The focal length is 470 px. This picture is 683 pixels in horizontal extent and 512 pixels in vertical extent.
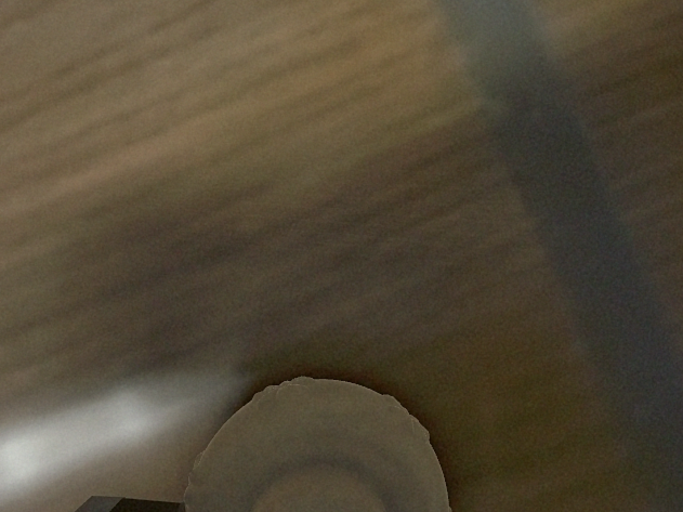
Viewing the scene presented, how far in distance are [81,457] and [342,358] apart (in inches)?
2.33

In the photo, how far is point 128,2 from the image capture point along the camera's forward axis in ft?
0.339

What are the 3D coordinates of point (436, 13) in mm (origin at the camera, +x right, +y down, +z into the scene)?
(22, -55, 104)

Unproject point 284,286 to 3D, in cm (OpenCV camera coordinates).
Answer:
(-1.2, 0.7, 10.3)

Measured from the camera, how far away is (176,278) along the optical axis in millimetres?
103

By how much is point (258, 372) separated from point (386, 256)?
3.8cm

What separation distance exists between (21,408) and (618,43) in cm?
15.5

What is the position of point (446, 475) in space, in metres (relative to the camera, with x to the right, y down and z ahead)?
(0.023, 0.049, 0.103)

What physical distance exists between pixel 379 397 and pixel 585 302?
0.171ft

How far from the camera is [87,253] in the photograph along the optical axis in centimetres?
10.2

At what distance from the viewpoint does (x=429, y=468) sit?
8.7cm

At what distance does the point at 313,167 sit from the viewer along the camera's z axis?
103 mm

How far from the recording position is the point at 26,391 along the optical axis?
0.102m

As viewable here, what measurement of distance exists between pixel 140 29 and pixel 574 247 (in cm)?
10.8

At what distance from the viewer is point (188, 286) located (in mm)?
103

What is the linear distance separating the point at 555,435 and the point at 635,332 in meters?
0.030

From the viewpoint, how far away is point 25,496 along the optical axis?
0.333 feet

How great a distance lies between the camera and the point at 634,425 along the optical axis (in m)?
0.104
